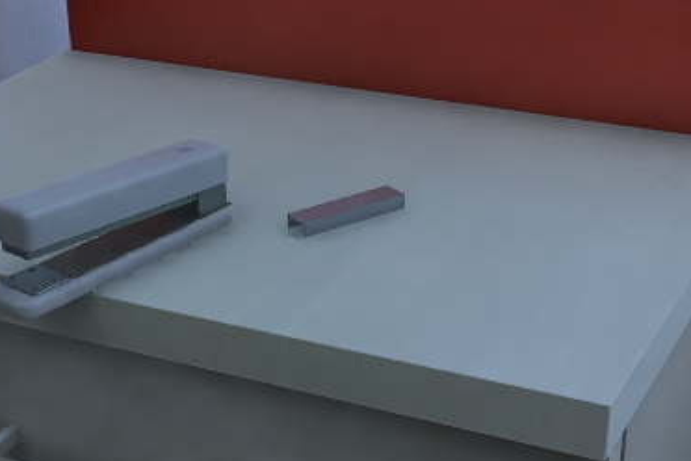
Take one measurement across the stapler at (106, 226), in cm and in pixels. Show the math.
Physical size ≈ 4.2 cm
Opposite edges: (89, 171), (122, 274)
Size in the image = √((122 − 89)² + (274 − 171)²) = 108 px
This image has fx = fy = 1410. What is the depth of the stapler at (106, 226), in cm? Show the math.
Distance = focal length × physical size ÷ size in the image = 1410 × 4.2 ÷ 108 = 54.8 cm
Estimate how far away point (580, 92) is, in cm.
67.8
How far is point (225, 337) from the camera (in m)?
0.522
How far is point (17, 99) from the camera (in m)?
0.751
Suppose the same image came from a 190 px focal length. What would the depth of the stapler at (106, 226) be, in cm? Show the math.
Distance = focal length × physical size ÷ size in the image = 190 × 4.2 ÷ 108 = 7.4 cm
